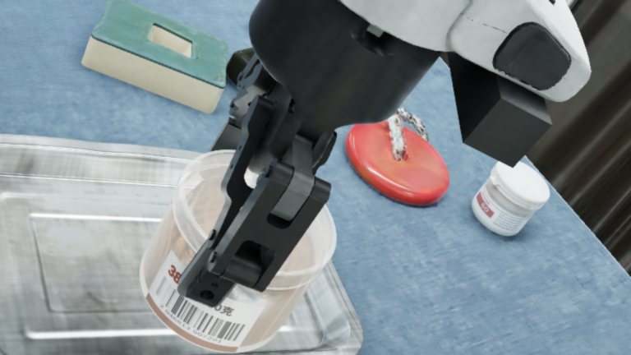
The red disc @ (x=423, y=172) is how far from the small white jar @ (x=503, y=209)? Report lengths in centimetres.
Answer: 7.2 centimetres
The red disc @ (x=423, y=172) nearer to the lens than the point at (x=320, y=145)? Answer yes or no.
Answer: No
Of the point at (x=75, y=242) and the small white jar @ (x=503, y=209), which one is farther from the camera?
Answer: The small white jar @ (x=503, y=209)
Camera-to-point at (x=356, y=197) range? Report lengths in centimetres.
Answer: 73.3 centimetres
Is the point at (x=108, y=265) farther from the camera than the point at (x=490, y=316), or is it the other way around?
Answer: The point at (x=490, y=316)
Where along the depth axis is the point at (x=204, y=42), counting from the camera? Report lengths in centimetres.
Answer: 74.8 centimetres
